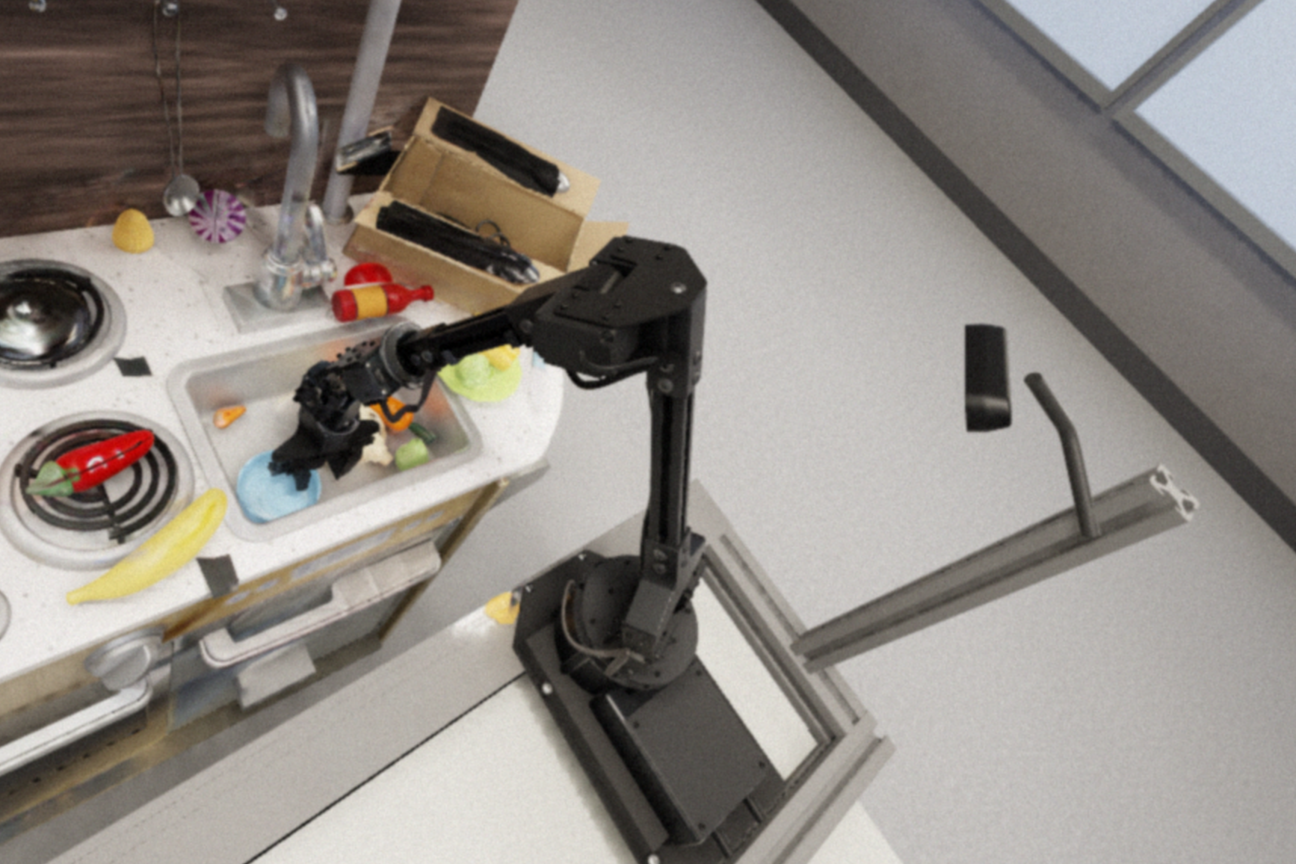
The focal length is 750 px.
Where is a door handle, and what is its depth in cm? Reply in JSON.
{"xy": [216, 653], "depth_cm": 68.6}
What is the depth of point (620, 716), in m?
0.566
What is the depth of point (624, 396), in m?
1.668
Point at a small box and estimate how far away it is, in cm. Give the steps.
Location: (416, 183)
Edges: (351, 143), (578, 242)
Apparent span = √((578 - 351)² + (242 - 143)²) = 248 px
Actual span ≈ 27.3 cm
Distance from the camera = focal length × actual span / apparent span = 750 × 27.3 / 248 = 82.6 cm
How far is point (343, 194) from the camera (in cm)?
83.4
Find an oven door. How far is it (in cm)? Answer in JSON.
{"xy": [83, 724], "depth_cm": 61.2}
